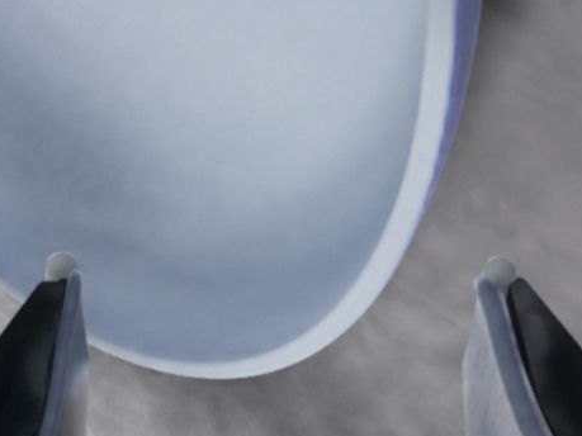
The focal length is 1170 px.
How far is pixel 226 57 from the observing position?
18.3cm

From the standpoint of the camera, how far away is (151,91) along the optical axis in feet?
0.666

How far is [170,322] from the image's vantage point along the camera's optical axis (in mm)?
206

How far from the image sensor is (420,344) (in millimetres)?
193

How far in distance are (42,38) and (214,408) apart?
0.090 metres

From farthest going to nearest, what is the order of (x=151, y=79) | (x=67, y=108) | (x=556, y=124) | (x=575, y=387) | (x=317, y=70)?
(x=67, y=108)
(x=151, y=79)
(x=317, y=70)
(x=556, y=124)
(x=575, y=387)

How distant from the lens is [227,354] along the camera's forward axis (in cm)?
18.5

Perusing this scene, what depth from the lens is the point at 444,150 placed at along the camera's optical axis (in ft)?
0.421

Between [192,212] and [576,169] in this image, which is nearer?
[576,169]

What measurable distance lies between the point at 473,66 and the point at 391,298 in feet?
0.169

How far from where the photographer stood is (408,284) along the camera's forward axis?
18.7 cm

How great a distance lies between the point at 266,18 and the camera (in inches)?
6.75

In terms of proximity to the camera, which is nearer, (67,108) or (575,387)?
(575,387)

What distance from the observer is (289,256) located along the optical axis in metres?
0.188

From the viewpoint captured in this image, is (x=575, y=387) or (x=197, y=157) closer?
(x=575, y=387)

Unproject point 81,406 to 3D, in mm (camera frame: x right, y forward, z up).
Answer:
(-16, 90, -15)

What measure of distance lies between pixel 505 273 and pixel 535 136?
0.223ft

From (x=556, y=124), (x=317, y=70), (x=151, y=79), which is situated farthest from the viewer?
(x=151, y=79)

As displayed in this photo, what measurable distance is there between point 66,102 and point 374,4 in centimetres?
9.0

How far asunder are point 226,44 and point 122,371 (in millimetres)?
123

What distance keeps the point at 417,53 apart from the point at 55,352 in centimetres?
8.2

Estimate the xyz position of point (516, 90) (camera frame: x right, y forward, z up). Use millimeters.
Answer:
(29, 150, 16)

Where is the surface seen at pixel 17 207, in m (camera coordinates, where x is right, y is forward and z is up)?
(-0.056, 0.239, 0.002)
